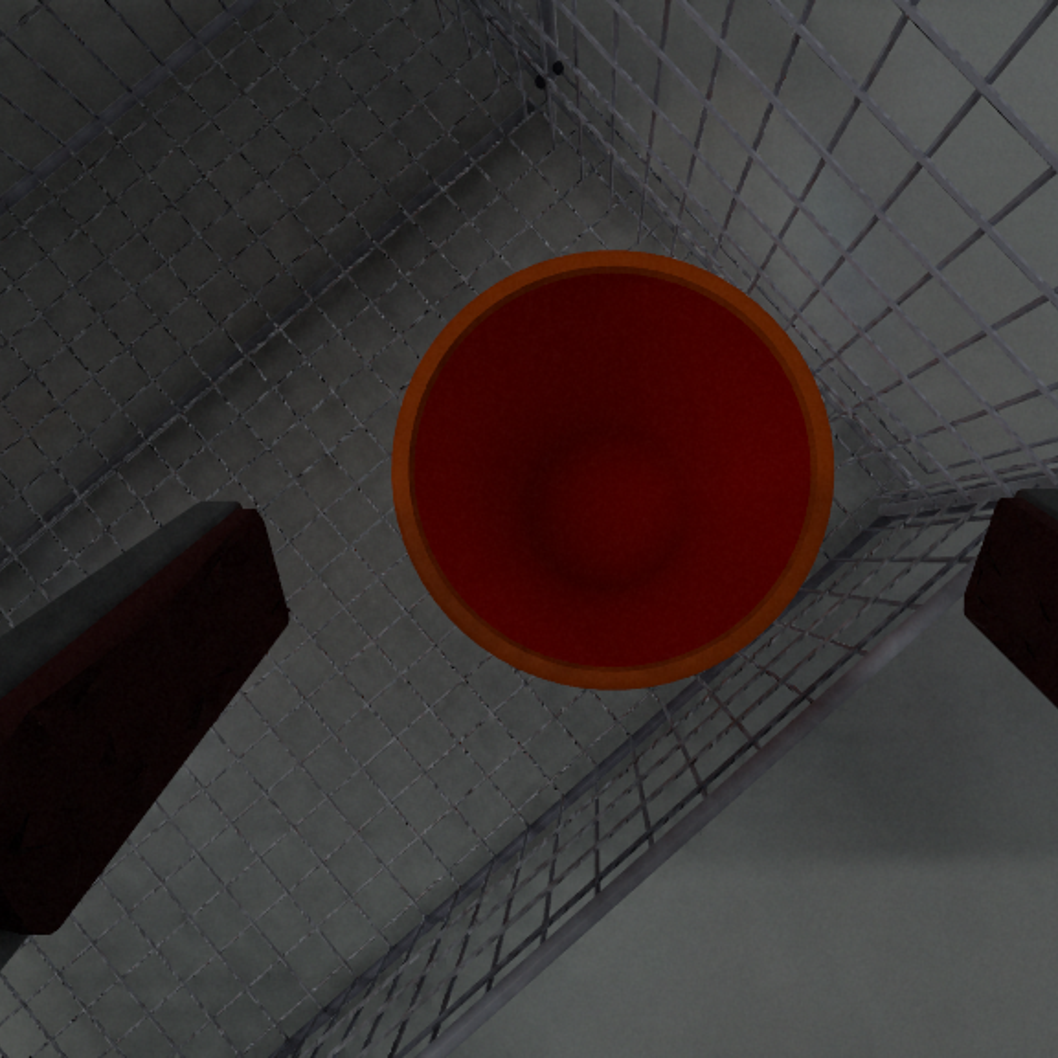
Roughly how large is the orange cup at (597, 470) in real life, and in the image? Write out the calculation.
Actual size: about 6.9 cm
Opposite edges: (391, 470), (833, 470)
Size in the image = 833 - 391 = 442 px
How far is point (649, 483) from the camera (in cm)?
17.6
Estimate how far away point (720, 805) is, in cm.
10.4
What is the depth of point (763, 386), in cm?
10.7
